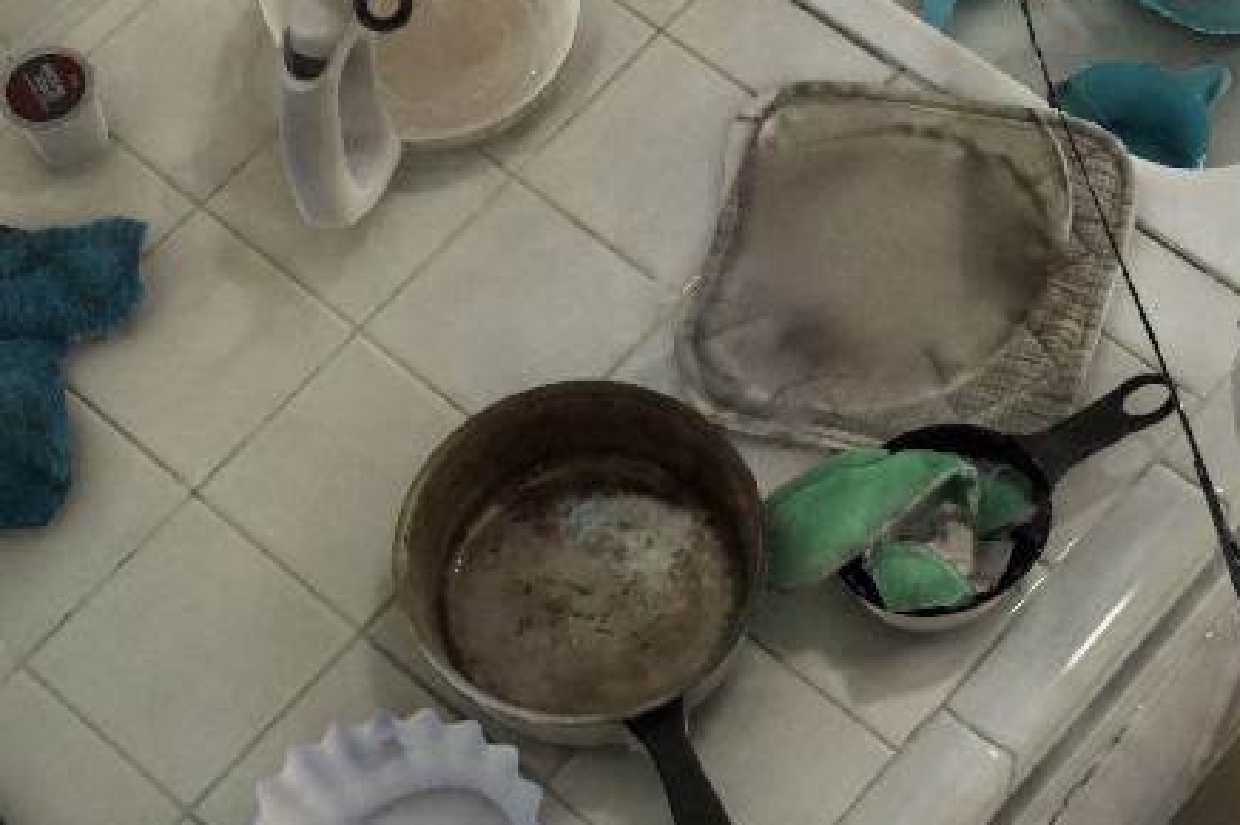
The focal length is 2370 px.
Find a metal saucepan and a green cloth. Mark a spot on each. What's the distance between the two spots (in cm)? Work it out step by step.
Metal saucepan: pixel (618, 530), depth: about 109.2 cm
Green cloth: pixel (866, 504), depth: about 102.4 cm
Gap in the image plane: about 10.9 cm
Depth gap = 109.2 - 102.4 = 6.8 cm
Straight-line distance = sqrt(gap in the image plane^2 + depth gap^2) = sqrt(10.9^2 + 6.8^2) = 12.8 cm
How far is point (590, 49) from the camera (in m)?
1.205
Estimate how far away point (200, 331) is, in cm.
115.3
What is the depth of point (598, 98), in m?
1.192
